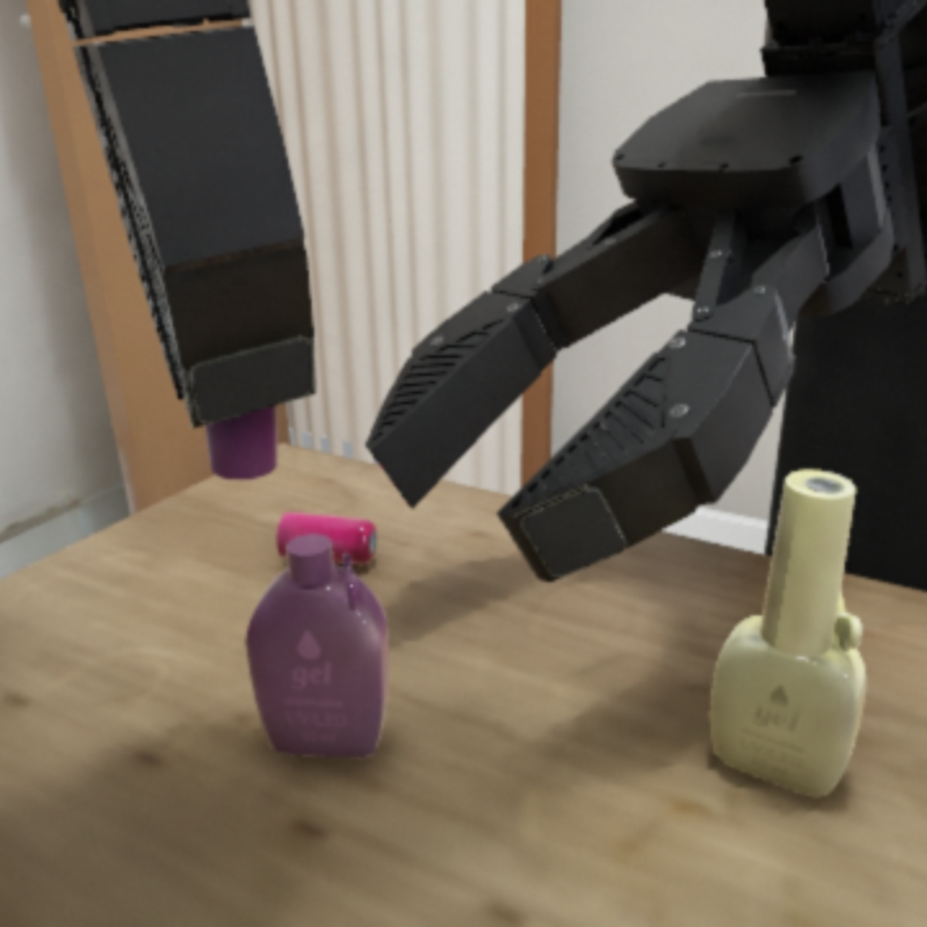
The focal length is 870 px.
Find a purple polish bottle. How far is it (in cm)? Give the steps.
Position in the image: (323, 650)
Opposite edges: (244, 646), (388, 646)
Size in pixels = 388 - 244 = 144 px
Real size ≈ 3.8 cm
Depth = focal length * real size / size in pixels = 870 * 3.8 / 144 = 23.0 cm
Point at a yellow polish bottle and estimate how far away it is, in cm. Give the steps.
Position in the image: (794, 740)
Opposite edges: (711, 692), (865, 692)
Size in pixels = 865 - 711 = 154 px
Real size ≈ 3.8 cm
Depth = focal length * real size / size in pixels = 870 * 3.8 / 154 = 21.5 cm
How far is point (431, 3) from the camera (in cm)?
167.7
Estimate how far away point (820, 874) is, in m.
0.206
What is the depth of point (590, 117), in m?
1.621
